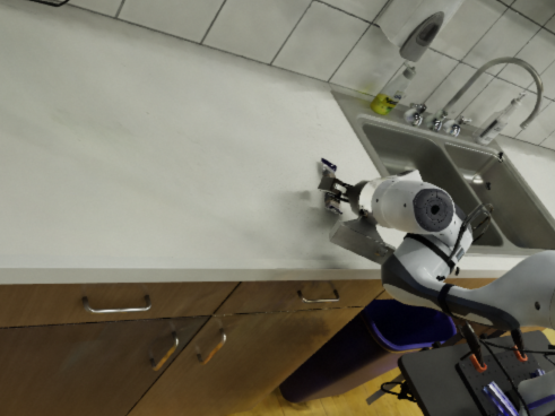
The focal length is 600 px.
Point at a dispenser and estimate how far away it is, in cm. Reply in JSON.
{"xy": [417, 48], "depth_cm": 150.6}
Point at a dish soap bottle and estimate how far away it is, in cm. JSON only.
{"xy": [397, 92], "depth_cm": 165.1}
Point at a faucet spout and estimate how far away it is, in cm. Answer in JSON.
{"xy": [494, 62], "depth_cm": 172.6}
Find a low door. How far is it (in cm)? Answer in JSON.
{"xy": [201, 382], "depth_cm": 139.3}
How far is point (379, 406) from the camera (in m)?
2.211
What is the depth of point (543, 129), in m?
2.376
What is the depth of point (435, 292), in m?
0.930
